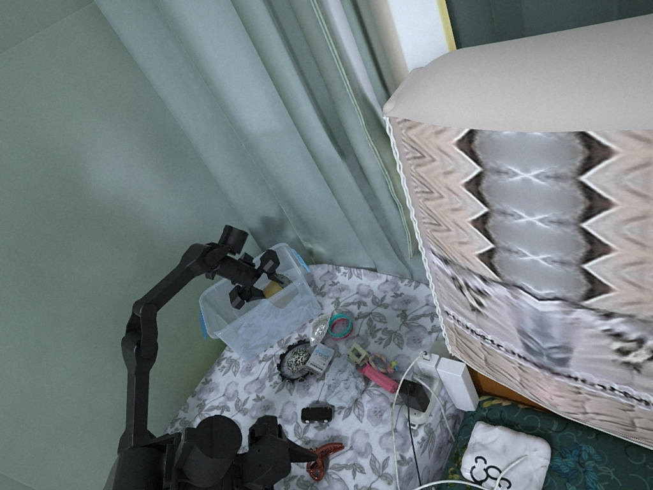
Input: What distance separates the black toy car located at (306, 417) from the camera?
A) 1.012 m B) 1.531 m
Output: A
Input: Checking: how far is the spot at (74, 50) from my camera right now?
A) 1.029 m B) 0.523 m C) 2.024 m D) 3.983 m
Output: A
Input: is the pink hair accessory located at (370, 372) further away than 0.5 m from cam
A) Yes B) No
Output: A
